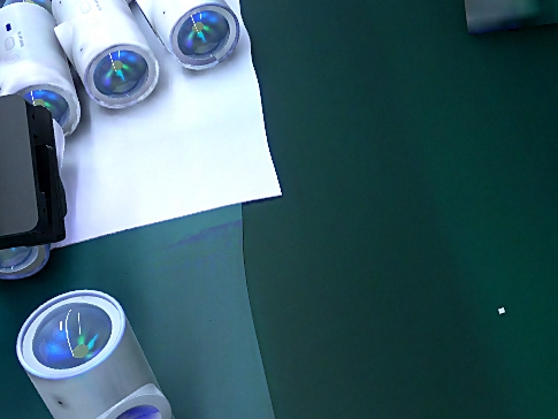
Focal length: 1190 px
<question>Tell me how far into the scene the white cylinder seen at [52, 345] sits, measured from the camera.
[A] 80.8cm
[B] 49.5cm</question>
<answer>B</answer>
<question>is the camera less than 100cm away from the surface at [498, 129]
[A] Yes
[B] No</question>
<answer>A</answer>
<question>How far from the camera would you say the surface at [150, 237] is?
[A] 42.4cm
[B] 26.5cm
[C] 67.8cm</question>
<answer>C</answer>
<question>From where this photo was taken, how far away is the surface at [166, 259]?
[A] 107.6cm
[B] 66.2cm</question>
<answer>B</answer>
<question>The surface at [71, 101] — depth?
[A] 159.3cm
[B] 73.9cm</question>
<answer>B</answer>
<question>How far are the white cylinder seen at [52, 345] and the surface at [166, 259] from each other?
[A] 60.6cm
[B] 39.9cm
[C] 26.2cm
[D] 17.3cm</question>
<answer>D</answer>
